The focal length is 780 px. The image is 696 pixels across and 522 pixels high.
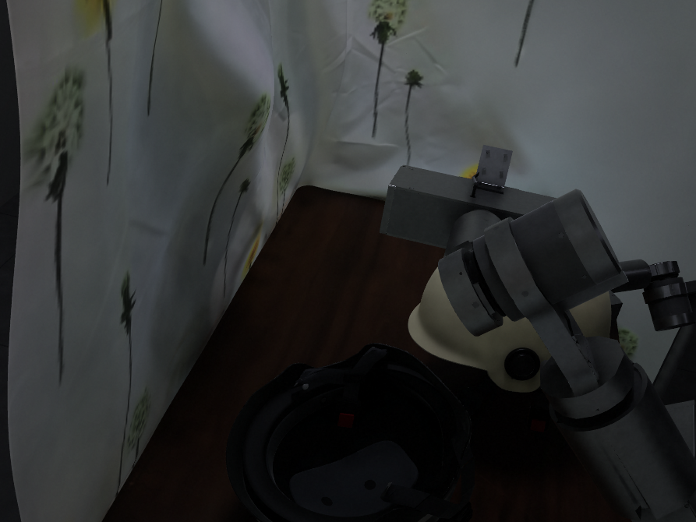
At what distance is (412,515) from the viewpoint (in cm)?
73.4

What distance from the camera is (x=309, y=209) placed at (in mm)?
1454

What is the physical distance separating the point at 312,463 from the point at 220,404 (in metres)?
0.182

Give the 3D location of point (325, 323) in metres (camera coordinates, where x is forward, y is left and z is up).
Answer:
(1.174, 0.034, -0.095)

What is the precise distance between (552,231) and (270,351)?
693mm

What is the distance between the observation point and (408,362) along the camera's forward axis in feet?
2.896

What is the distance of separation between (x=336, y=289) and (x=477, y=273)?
0.767 m

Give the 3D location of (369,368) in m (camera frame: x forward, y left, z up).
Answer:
(0.875, -0.025, -0.121)

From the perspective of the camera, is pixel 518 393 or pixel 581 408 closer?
pixel 581 408

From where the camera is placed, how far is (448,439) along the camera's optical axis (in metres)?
0.808

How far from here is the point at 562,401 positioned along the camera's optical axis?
0.520 metres

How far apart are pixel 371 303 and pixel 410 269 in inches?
5.03

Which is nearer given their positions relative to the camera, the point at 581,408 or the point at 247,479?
the point at 581,408

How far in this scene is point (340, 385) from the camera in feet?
2.920

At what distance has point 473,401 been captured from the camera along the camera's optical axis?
3.486 feet

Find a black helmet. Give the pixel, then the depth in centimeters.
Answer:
(379, 454), 90.2 centimeters

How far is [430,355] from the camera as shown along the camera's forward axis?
114.3cm

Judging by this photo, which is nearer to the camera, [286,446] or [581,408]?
[581,408]
